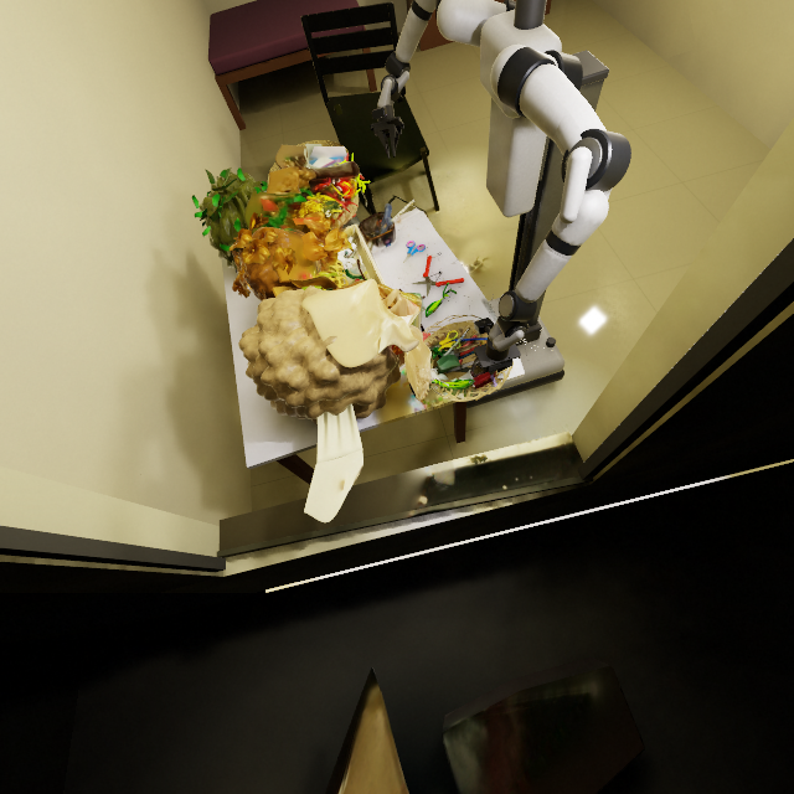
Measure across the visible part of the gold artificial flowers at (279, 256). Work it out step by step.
Actual size: about 33.2 cm
Edge pixels: (233, 256), (337, 256)
Size in pixels = 337 - 233 = 104 px
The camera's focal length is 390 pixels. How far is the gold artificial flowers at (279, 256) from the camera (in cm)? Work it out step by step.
Depth = focal length * actual size / size in pixels = 390 * 33.2 / 104 = 124.5 cm
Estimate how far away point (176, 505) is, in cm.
130.0
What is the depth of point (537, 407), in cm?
182.1
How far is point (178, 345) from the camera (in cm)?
155.7
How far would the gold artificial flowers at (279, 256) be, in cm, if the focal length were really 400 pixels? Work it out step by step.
Depth = focal length * actual size / size in pixels = 400 * 33.2 / 104 = 127.7 cm
